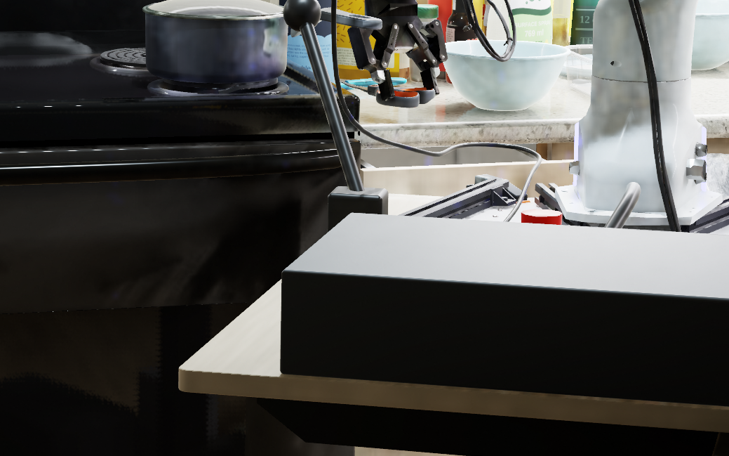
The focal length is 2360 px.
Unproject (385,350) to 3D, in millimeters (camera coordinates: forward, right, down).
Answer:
(1965, 17, 101)

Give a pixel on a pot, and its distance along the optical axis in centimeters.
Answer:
[239, 52], 303.0 centimeters

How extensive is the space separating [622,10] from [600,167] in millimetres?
179

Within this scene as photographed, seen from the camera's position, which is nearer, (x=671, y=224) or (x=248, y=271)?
(x=671, y=224)

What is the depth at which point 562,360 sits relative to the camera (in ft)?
6.355

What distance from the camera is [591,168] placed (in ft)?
8.359

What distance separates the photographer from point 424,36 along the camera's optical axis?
319.6cm

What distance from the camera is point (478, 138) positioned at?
316.0cm

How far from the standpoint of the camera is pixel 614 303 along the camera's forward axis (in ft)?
6.298

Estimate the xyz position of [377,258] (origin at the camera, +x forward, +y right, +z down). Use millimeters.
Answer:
(2029, 11, 26)

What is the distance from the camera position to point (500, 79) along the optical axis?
3.203 metres

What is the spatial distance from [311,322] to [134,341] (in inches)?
40.68

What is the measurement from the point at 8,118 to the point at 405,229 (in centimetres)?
87.3

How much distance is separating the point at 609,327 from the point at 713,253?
0.198 meters

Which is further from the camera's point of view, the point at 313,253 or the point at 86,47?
the point at 86,47

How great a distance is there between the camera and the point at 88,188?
2.921m

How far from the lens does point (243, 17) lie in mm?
3020

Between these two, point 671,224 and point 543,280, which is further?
point 671,224
